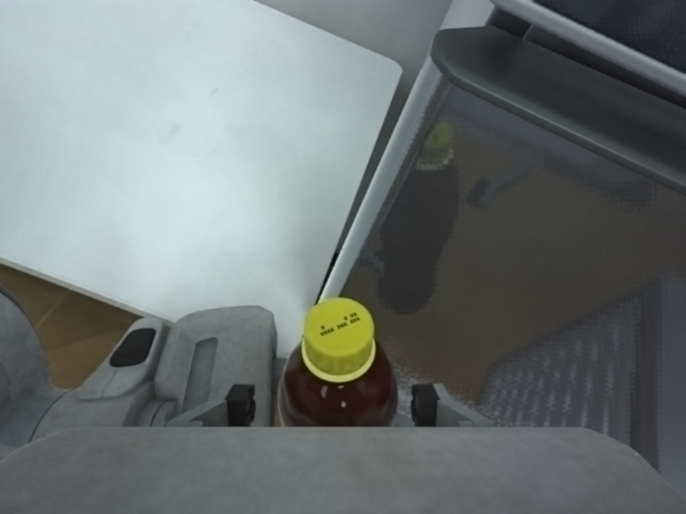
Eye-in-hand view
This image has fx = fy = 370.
The picture puts the spot at (211, 49) at a depth of 56.7 cm.
The z-distance from the camera to the spot at (585, 258) is 17.7 cm.
Ranking the spot at (194, 362) and the spot at (669, 326) by depth, the farther comes out as the spot at (194, 362).
Of the spot at (108, 482) and the spot at (395, 294), the one farther from the camera is the spot at (395, 294).
